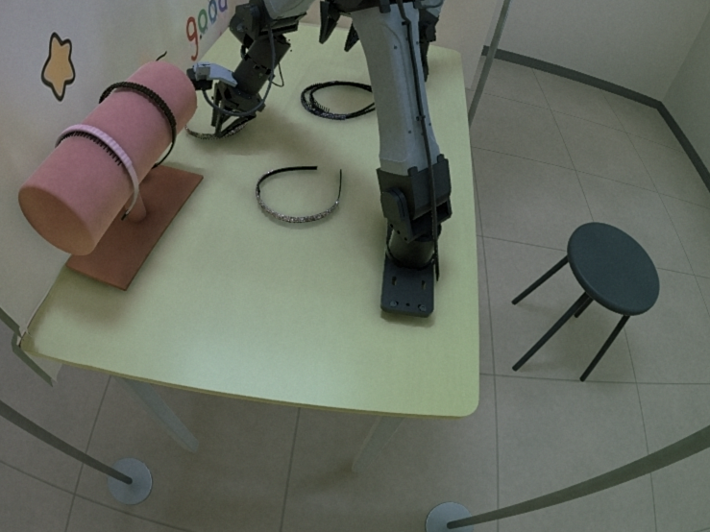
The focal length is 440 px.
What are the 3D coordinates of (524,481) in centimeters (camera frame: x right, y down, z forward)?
(50.0, 64.9, 113.6)

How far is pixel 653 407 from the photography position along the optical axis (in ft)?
4.28

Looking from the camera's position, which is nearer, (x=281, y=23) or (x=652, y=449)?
(x=281, y=23)

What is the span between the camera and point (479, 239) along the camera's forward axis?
169.6 centimetres

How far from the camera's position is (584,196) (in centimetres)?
196.3

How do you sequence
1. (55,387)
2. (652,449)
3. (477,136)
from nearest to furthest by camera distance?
(55,387) → (652,449) → (477,136)

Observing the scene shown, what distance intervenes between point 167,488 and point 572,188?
2.11m

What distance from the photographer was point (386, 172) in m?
0.52

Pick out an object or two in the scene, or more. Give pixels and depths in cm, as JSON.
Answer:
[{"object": "beaded headband", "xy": [266, 209], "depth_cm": 64.8}, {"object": "black headband", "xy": [154, 94], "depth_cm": 50.9}, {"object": "pink headband display stand", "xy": [57, 208], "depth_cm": 40.4}, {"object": "light pink headband", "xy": [113, 144], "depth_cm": 44.7}]

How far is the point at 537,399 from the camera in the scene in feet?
4.28

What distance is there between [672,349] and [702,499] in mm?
644

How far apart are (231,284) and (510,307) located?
3.911ft

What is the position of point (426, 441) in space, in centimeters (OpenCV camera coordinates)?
(20.4, 51.2, 119.8)

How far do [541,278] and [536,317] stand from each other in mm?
213

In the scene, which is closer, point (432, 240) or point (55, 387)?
point (432, 240)

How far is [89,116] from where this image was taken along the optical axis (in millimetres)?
467

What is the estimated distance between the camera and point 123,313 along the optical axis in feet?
1.74

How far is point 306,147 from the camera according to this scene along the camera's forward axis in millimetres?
769
